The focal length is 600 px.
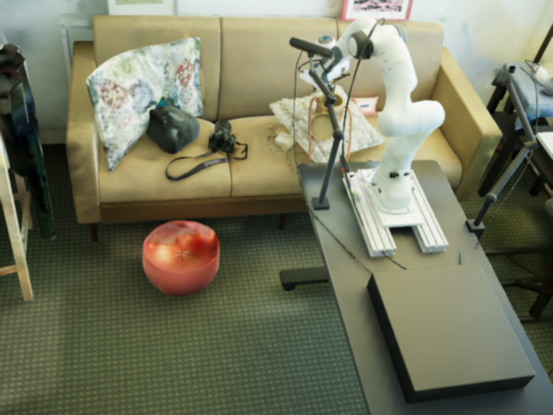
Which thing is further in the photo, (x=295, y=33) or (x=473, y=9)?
(x=473, y=9)

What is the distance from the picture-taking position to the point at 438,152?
303.4 centimetres

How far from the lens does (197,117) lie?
313.1cm

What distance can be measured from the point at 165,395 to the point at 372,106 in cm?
177.4

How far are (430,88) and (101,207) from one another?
184.3cm

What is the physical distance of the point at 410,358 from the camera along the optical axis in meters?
1.805

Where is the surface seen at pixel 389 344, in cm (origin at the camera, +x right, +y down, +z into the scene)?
(35.8, 43.6, 190.0)

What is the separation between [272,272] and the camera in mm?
2962

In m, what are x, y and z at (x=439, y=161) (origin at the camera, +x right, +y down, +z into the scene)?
(0.818, -0.229, 2.996)

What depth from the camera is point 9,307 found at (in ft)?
8.706

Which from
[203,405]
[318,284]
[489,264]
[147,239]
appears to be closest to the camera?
[489,264]

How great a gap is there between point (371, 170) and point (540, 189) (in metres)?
1.652

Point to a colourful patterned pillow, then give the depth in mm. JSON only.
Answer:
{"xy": [169, 80], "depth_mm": 2721}

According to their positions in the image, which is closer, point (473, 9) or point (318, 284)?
point (318, 284)

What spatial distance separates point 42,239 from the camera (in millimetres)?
2925

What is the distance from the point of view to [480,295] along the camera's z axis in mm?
2000

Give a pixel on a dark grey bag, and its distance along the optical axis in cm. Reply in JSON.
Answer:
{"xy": [177, 135], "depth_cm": 264.9}

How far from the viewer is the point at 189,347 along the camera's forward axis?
2629 millimetres

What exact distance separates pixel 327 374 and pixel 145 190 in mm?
1149
